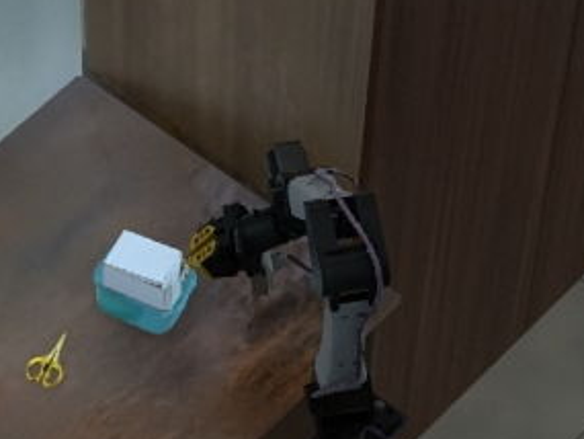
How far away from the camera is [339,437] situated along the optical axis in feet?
14.334

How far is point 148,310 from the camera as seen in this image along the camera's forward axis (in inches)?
177.72

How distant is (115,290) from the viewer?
14.876 feet

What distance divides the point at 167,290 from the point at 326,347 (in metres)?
0.317

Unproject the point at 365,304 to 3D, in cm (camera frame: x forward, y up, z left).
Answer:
(418.0, -11.0, -9.6)

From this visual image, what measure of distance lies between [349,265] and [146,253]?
474mm

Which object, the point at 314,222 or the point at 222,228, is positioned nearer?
the point at 314,222

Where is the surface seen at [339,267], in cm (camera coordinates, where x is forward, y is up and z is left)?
(412.5, -6.2, -6.0)

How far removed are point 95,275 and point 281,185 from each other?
1.098 feet

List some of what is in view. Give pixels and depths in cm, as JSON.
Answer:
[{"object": "white box", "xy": [146, 267], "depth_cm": 449.6}, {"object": "turquoise plastic container", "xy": [109, 302], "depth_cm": 454.4}]

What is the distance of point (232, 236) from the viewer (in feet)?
14.616

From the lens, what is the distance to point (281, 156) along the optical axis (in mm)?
4439

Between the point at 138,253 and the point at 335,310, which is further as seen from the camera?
the point at 138,253

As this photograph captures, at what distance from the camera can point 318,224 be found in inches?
162.81

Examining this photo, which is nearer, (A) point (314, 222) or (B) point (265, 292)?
(A) point (314, 222)

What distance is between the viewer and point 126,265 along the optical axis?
449.7 centimetres

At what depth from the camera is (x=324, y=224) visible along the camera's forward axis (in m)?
4.136

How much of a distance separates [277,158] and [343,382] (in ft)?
1.139
